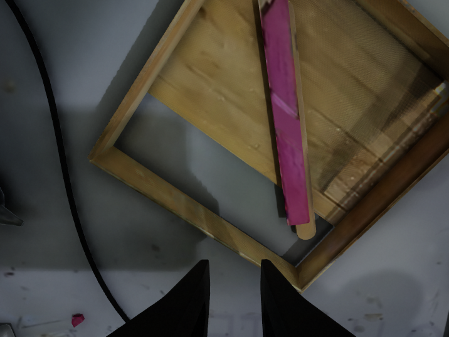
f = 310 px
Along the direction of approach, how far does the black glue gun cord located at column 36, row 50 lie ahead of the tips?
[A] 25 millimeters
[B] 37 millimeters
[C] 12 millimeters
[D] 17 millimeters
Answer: B
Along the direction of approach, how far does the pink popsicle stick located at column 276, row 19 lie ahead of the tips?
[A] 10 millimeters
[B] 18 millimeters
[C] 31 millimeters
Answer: C
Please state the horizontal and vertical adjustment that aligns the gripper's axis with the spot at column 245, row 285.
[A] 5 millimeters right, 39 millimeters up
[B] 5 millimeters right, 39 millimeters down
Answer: B
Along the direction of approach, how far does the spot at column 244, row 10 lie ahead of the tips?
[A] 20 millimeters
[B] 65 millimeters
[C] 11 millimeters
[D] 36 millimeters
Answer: D
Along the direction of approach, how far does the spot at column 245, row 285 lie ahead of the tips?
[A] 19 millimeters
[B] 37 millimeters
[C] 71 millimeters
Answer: B
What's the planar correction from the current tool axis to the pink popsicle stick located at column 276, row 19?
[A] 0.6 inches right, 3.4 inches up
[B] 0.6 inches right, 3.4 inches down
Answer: A
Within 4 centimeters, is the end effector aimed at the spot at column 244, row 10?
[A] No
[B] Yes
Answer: A
